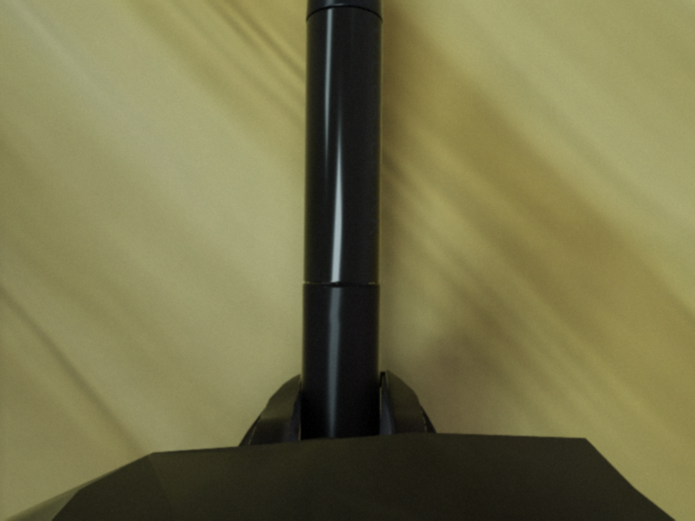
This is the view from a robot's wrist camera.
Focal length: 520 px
Query: Of the two, point <685, 185> and the black marker pen at pixel <342, 72>, which one is farther back?
Result: point <685, 185>
Query: camera to point <180, 409> distance pls
Give it in inches.
Result: approx. 6.1 in
Query: How far is point <80, 49> from me, looking through this camera? Give it in inches.
Result: approx. 6.5 in
Query: Compute the norm of the vector from the black marker pen at pixel <342, 72> to point <80, 49>. Give it in inches.
Result: approx. 4.0 in
Query: Point <118, 421> — depth? Give it in inches.
Result: approx. 6.1 in
Query: Using depth, how far is point <631, 127> from point <118, 421>? Give it in inches.
Result: approx. 7.2 in
Query: Length of the straight line joining point <458, 187> and point <180, 409>? Give it in inches.
Result: approx. 4.3 in
